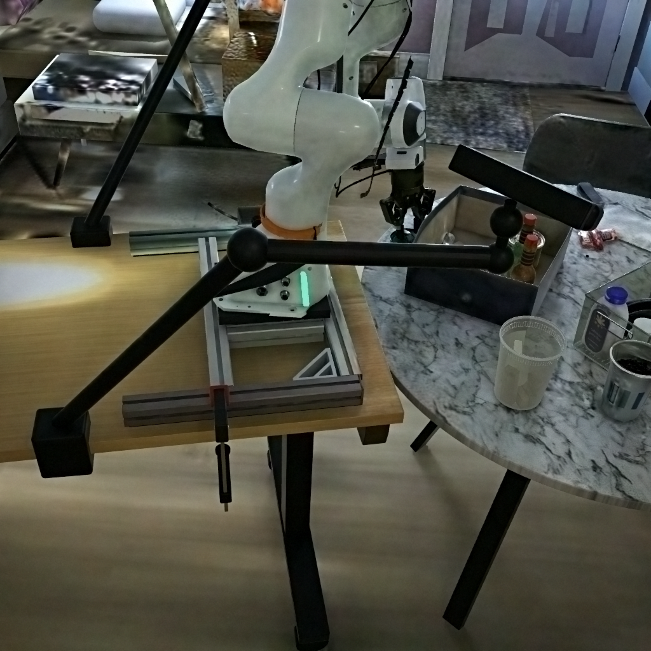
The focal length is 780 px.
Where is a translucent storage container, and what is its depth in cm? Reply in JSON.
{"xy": [541, 346], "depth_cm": 141.5}
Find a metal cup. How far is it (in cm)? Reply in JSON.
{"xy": [623, 401], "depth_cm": 136.1}
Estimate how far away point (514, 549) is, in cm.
206.2
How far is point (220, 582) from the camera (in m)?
1.950
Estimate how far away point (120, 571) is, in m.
1.963
